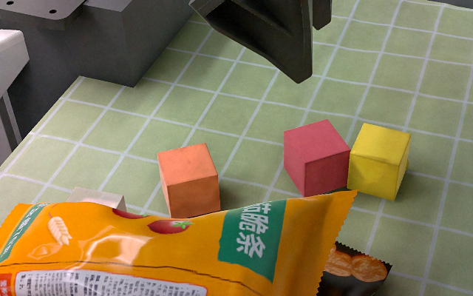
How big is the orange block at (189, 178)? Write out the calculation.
Real size ≈ 4.8 cm
Edge pixels: (182, 147), (197, 215)
Size in pixels = √((197 − 182)² + (215 − 147)²) = 70 px
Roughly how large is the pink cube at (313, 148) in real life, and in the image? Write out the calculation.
Real size ≈ 5.0 cm
Edge pixels: (307, 124), (326, 191)
Size in pixels = √((326 − 307)² + (191 − 124)²) = 70 px
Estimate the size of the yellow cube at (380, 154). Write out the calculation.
Real size ≈ 4.8 cm
Edge pixels: (370, 194), (387, 128)
Size in pixels = √((387 − 370)² + (194 − 128)²) = 68 px
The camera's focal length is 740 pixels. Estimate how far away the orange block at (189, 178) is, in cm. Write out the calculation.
Depth = focal length × real size / size in pixels = 740 × 4.8 / 70 = 50.7 cm
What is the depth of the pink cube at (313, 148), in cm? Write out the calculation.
Depth = focal length × real size / size in pixels = 740 × 5.0 / 70 = 52.9 cm
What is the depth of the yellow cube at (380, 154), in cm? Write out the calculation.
Depth = focal length × real size / size in pixels = 740 × 4.8 / 68 = 52.2 cm
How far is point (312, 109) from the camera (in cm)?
60.1
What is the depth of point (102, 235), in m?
0.373
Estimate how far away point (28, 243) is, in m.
0.384
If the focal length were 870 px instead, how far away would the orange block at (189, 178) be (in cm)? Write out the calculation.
Depth = focal length × real size / size in pixels = 870 × 4.8 / 70 = 59.7 cm
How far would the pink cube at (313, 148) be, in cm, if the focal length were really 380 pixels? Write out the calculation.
Depth = focal length × real size / size in pixels = 380 × 5.0 / 70 = 27.1 cm
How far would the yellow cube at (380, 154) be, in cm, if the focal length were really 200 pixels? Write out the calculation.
Depth = focal length × real size / size in pixels = 200 × 4.8 / 68 = 14.1 cm
